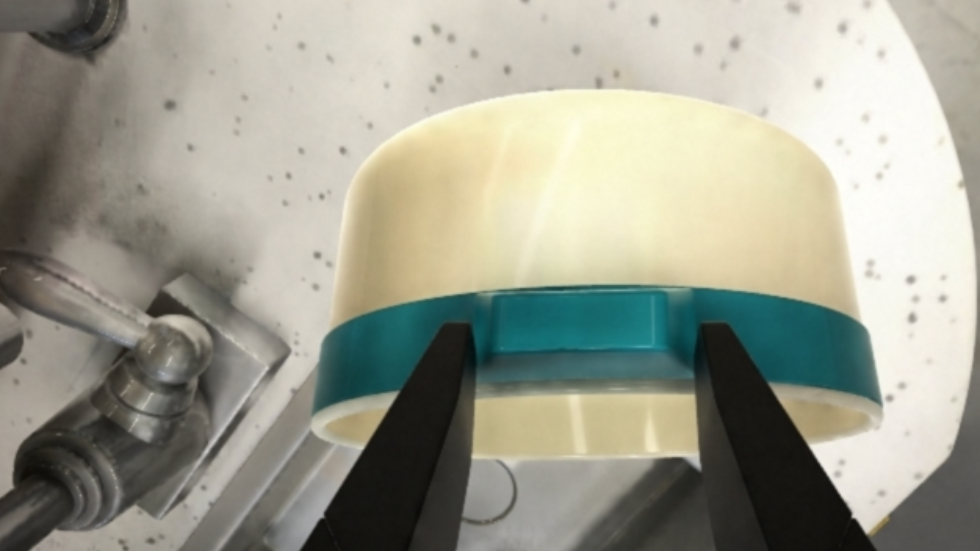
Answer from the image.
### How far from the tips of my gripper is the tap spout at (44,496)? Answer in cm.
~22.1 cm

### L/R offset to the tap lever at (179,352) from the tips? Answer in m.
Left by 0.133 m

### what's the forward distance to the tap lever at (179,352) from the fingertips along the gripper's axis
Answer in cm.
~8.7 cm

